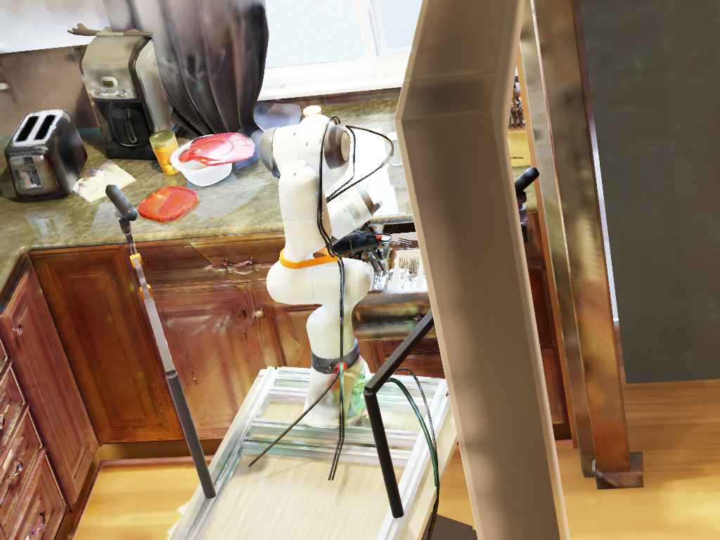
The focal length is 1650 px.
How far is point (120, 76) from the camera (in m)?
4.877
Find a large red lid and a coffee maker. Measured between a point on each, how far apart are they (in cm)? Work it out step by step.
Large red lid: at (233, 143), depth ≈ 486.3 cm
Coffee maker: at (124, 125), depth ≈ 499.0 cm
Gap in the image plane ≈ 34.6 cm
Depth gap = 499.0 − 486.3 = 12.7 cm
Distance = √(gap in the image plane² + depth gap²) = √(34.6² + 12.7²) = 36.9 cm
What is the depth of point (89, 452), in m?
5.178
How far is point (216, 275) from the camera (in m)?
4.778
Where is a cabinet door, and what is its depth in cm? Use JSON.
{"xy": [102, 356], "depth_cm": 503.9}
